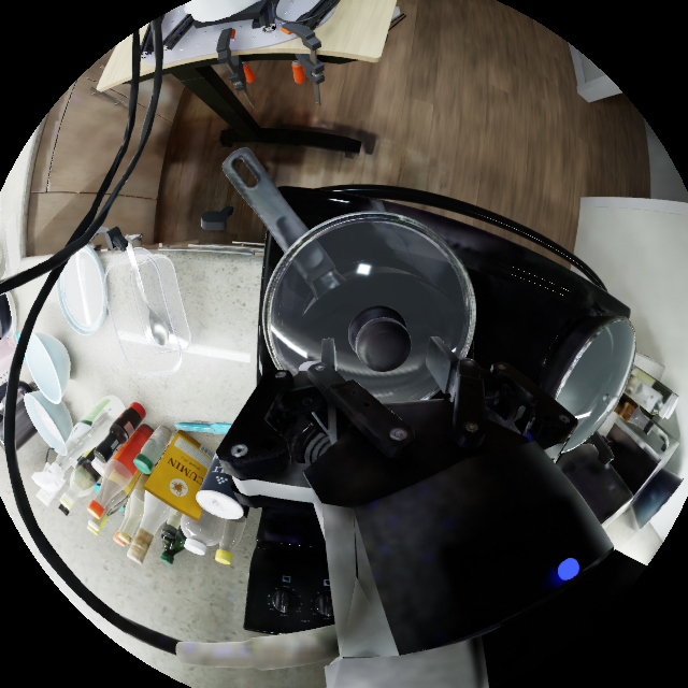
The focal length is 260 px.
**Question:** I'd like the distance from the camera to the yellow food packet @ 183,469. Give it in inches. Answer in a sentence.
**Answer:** The yellow food packet @ 183,469 appears at a camera distance of 15.1 inches.

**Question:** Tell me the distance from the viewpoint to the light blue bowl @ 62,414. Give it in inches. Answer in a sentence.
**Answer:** Measured from the camera, the light blue bowl @ 62,414 is 15.3 inches away.

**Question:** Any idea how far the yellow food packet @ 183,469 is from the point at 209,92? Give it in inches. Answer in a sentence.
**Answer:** Measured point to point, the yellow food packet @ 183,469 and the point at 209,92 are 37.9 inches apart.

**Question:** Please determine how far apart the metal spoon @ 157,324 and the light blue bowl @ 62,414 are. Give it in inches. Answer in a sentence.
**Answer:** distance from the metal spoon @ 157,324 to the light blue bowl @ 62,414 is roughly 20.3 inches

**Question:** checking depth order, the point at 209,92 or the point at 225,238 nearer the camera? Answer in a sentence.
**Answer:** Looking at the point at 209,92 and the point at 225,238, what sits nearer the lens is the point at 209,92.

